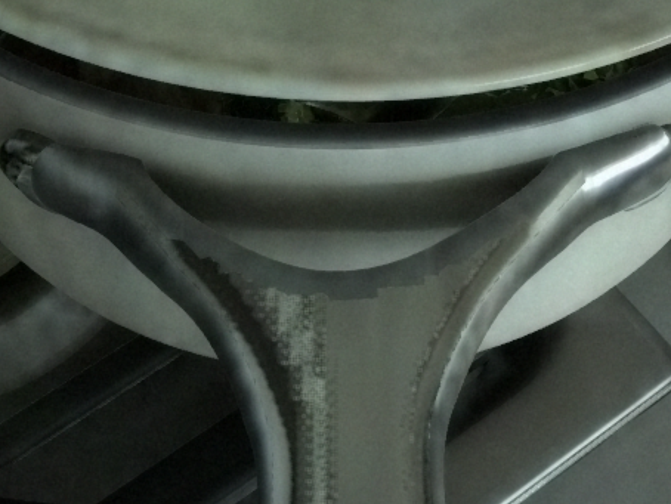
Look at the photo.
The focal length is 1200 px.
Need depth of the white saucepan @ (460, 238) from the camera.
16.5cm.
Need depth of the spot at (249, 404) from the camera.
15.5cm.
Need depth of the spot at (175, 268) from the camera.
16.5cm.
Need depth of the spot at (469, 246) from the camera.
16.4cm.
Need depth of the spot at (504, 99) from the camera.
28.1cm.
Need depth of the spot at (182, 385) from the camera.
33.5cm.
